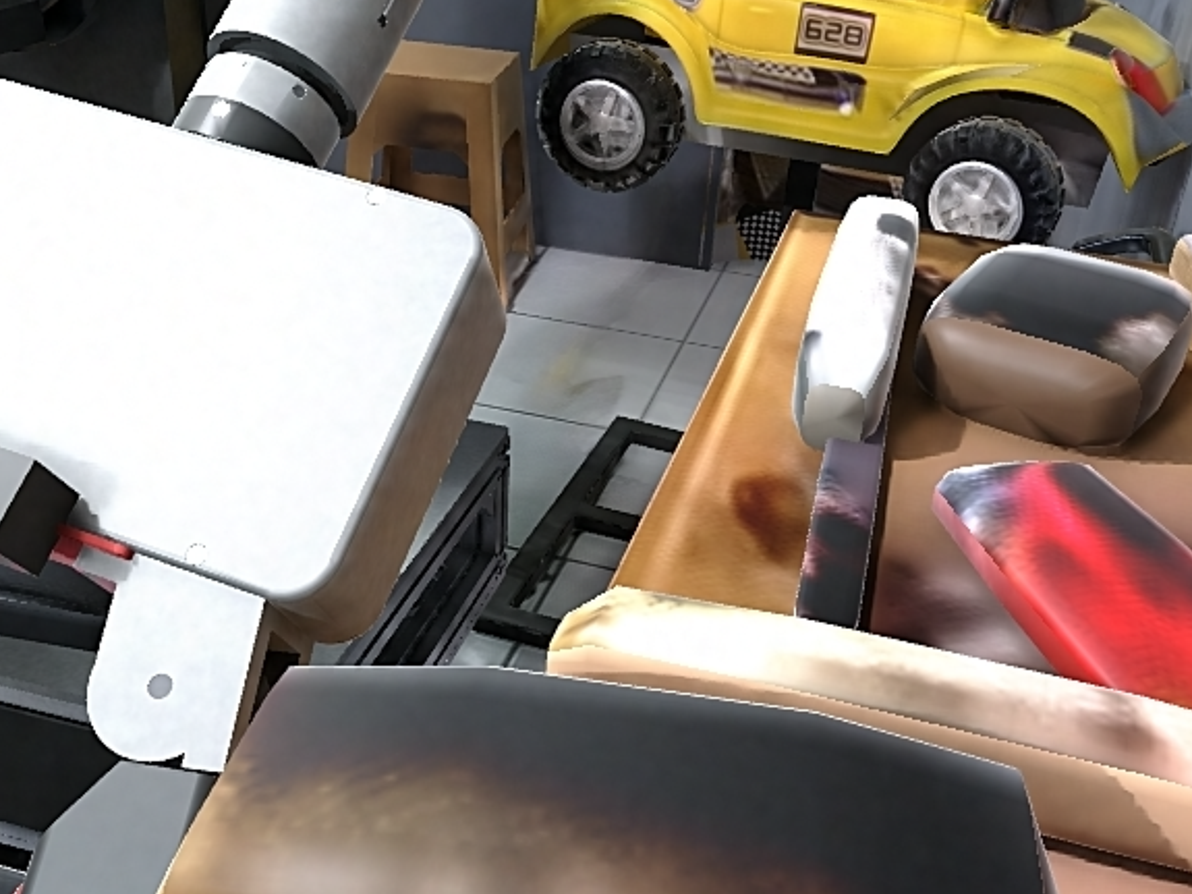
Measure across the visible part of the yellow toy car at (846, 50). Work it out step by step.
Real size ≈ 69.5 cm
Edge pixels: (535, 27), (1183, 76)
Size in the image = √((1183 - 535)² + (76 - 27)²) = 650 px
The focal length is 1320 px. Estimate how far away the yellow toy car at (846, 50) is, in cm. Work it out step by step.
Distance from the camera = focal length × real size / size in the image = 1320 × 69.5 / 650 = 141.1 cm
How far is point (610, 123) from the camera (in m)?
1.437
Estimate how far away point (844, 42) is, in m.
1.373
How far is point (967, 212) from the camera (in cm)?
136.6
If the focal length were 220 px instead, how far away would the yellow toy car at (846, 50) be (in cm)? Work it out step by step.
Distance from the camera = focal length × real size / size in the image = 220 × 69.5 / 650 = 23.5 cm
